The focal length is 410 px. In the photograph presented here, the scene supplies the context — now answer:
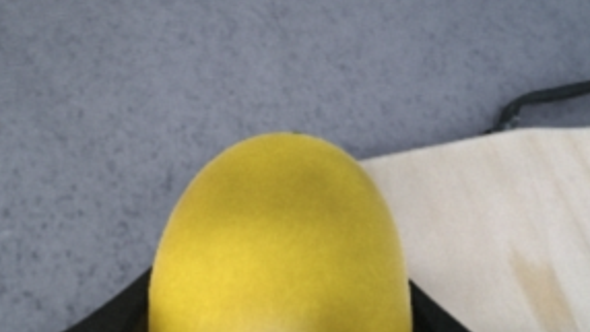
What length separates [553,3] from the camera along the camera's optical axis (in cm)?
27.4

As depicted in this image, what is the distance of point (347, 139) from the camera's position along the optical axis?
0.718ft

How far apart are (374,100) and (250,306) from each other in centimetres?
17.7

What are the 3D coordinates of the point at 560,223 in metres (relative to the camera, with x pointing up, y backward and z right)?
(-0.026, -0.188, 0.115)

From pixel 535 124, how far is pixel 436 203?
0.296ft

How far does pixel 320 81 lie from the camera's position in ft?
0.764

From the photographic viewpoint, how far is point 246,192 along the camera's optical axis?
84 mm

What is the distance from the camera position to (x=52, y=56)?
22.4cm

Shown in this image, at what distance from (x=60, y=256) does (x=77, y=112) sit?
0.256ft

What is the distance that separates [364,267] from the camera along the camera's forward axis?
0.080m

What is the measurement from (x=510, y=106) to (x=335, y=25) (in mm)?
107

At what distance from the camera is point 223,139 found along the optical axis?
21.2 cm

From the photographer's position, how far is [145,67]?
0.226 meters

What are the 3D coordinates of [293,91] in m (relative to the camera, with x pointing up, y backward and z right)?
(0.040, -0.228, -0.003)

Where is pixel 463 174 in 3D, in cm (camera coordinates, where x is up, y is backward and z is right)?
(-0.5, -19.4, 7.6)

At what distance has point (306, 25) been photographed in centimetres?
24.9
